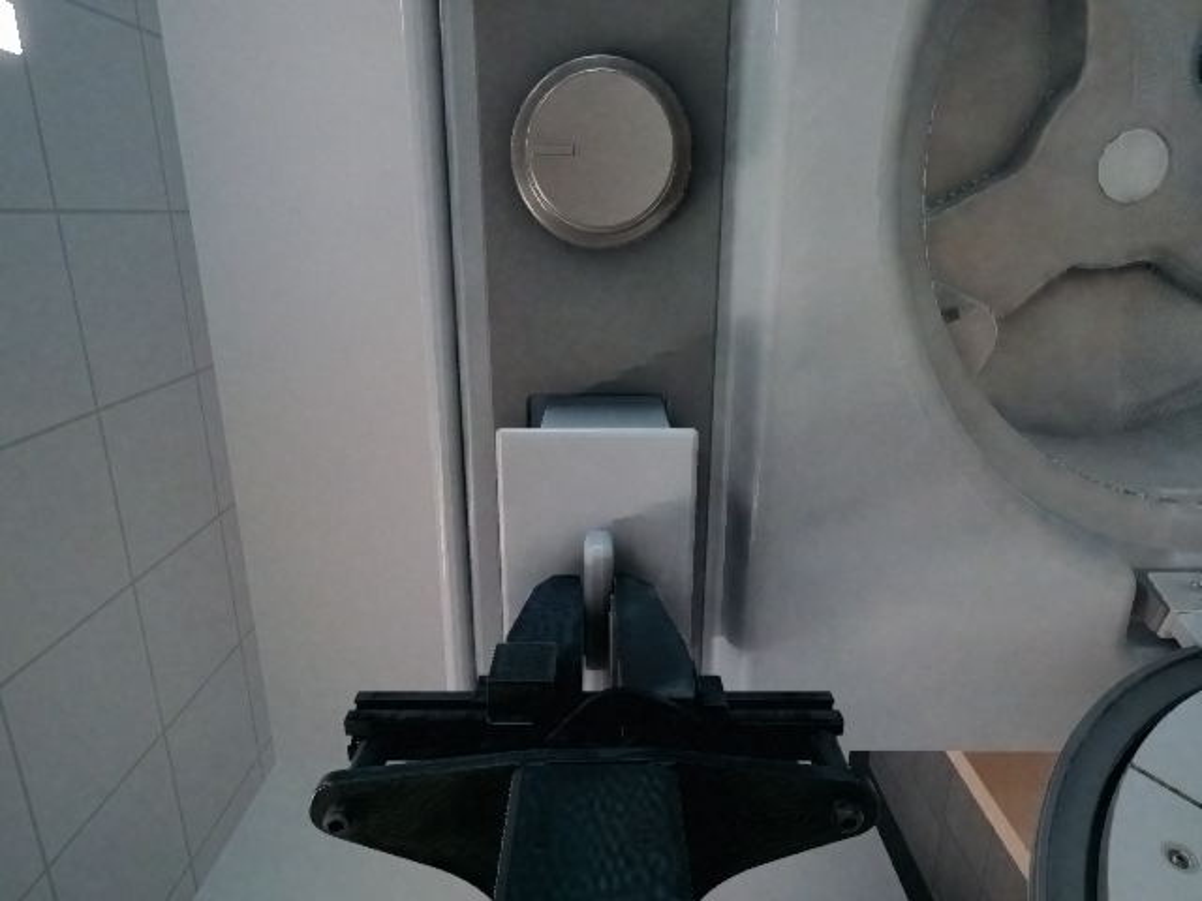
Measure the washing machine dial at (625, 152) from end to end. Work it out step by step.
Actual span ≈ 4.9 cm
Edge pixels: (510, 152), (690, 152)
Span in the image = 690 - 510 = 180 px
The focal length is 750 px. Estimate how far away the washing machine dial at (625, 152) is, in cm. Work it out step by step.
Distance = focal length · actual span / span in the image = 750 · 4.9 / 180 = 20.4 cm
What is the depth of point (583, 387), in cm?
22.9
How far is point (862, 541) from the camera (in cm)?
22.8
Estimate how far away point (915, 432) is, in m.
0.218
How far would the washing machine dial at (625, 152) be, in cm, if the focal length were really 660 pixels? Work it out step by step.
Distance = focal length · actual span / span in the image = 660 · 4.9 / 180 = 18.0 cm
